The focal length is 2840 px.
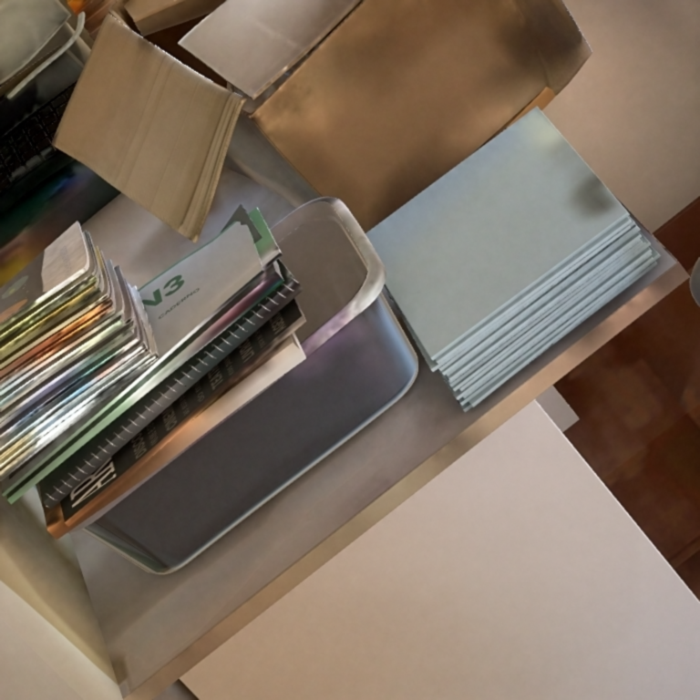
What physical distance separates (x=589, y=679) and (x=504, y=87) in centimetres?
56.4

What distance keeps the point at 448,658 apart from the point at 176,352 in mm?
447

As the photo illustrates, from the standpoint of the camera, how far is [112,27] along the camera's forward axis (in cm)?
292.6

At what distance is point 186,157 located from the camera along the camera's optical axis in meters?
2.674

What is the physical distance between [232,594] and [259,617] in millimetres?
172

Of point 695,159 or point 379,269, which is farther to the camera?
point 695,159

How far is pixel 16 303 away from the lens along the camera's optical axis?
2.459 m

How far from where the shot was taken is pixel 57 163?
10.389 feet

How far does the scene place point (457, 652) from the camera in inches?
103.75

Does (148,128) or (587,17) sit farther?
(587,17)

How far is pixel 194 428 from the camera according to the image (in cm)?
236.3

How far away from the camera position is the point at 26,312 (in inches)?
95.91

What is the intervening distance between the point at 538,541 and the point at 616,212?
0.392 meters

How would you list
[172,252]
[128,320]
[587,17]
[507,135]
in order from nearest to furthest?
[128,320]
[507,135]
[172,252]
[587,17]

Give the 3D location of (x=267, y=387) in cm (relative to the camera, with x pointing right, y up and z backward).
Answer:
(-7.0, -3.2, -239.3)

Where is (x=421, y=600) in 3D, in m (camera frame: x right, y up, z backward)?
(0.066, -0.229, -2.603)

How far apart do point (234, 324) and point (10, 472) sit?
0.742 ft

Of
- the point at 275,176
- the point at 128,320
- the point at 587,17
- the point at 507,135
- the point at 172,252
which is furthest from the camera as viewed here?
the point at 587,17

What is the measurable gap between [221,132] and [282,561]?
1.459 feet

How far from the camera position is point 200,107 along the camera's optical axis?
267.3 centimetres

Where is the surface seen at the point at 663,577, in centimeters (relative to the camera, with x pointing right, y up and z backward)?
(29.4, -21.3, -265.8)

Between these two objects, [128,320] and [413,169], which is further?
[413,169]

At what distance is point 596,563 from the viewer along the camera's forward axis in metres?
2.633
